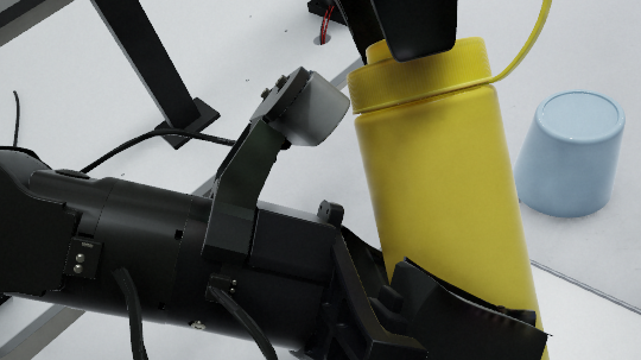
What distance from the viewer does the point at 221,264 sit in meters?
0.171

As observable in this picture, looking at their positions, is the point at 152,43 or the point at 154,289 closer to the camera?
the point at 154,289

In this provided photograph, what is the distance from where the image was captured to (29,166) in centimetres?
17.7

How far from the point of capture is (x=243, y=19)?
2.379 feet

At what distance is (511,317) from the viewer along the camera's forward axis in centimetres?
19.0

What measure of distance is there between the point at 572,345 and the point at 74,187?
0.984 feet

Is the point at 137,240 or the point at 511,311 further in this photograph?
the point at 511,311

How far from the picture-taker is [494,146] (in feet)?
0.635

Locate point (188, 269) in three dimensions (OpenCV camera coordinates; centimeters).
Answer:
(-5.0, 3.4, 16.7)

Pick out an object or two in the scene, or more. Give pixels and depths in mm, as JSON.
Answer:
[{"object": "light blue cup", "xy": [579, 133], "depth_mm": 345}]

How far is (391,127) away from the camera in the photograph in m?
0.192

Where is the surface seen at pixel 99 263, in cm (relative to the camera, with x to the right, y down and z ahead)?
(-8.1, 3.0, 15.7)

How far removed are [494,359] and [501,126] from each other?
9.4 centimetres

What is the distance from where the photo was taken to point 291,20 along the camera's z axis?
68.9cm

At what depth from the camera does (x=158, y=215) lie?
17.1cm

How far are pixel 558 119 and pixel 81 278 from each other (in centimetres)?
33.9

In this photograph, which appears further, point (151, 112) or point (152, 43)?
point (151, 112)

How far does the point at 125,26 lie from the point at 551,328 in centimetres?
46.1
